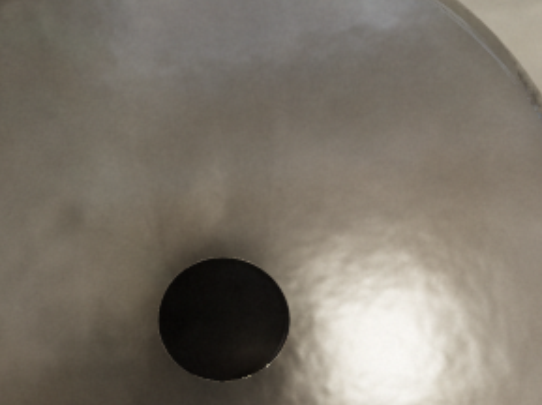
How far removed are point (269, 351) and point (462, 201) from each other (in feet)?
0.193

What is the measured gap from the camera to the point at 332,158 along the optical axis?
0.255 meters

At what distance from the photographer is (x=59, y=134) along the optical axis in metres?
0.252

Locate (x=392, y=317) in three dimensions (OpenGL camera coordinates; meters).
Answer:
(0.024, -0.023, -0.256)

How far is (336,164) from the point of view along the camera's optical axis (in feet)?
0.837

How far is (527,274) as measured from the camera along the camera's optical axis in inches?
10.22

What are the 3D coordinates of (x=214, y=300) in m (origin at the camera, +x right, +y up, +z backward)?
(-0.010, -0.017, -0.220)

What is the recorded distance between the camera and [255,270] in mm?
222

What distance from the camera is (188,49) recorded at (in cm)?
25.4

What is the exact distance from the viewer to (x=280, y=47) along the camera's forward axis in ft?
0.837

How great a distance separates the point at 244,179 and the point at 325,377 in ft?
0.139

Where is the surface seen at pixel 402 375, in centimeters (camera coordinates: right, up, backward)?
(2.6, -3.4, -25.7)

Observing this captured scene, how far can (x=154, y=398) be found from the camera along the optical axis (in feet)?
0.829

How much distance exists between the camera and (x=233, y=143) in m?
0.254
